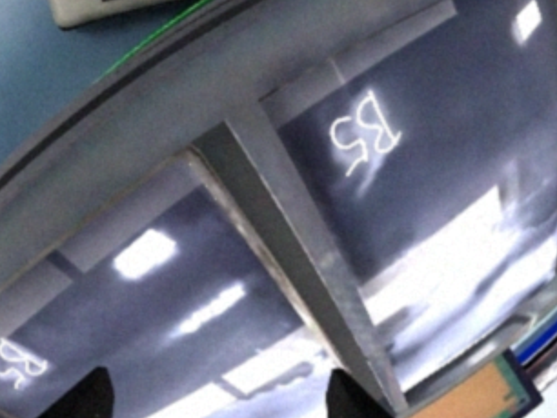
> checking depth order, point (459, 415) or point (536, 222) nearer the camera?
Point (536, 222).
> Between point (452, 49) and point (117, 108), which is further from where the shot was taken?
Point (452, 49).
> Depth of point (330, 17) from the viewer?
Approx. 10.8 cm.
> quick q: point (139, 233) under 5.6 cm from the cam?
No.
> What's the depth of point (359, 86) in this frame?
Approx. 13.5 cm.
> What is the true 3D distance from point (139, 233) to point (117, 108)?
Approx. 5.1 cm.
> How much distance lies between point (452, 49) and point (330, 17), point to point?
Approx. 6.4 cm.
